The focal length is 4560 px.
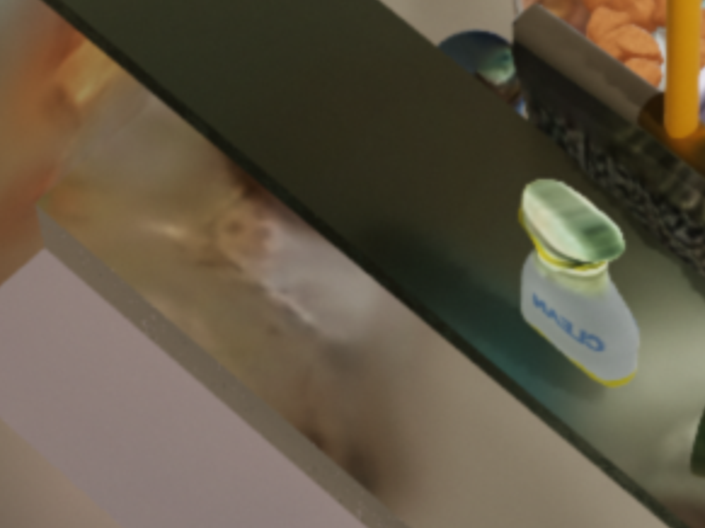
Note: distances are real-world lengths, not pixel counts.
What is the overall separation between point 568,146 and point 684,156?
0.604ft

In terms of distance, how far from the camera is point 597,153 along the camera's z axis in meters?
3.713

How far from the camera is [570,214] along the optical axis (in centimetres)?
344.9

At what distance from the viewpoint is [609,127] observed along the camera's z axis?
3.685 m

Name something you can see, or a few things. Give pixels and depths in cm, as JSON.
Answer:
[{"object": "white spray bottle", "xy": [572, 238], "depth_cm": 345.2}]

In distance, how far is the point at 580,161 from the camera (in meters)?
3.760

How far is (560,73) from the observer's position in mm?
3707

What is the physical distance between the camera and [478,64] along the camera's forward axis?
3.852m

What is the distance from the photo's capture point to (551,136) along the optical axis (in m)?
3.784

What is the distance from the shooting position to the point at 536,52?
3682 millimetres

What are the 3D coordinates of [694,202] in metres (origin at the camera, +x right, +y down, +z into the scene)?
(0.272, -0.049, 3.634)

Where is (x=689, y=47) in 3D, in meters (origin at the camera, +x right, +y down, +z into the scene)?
(0.257, -0.166, 3.479)
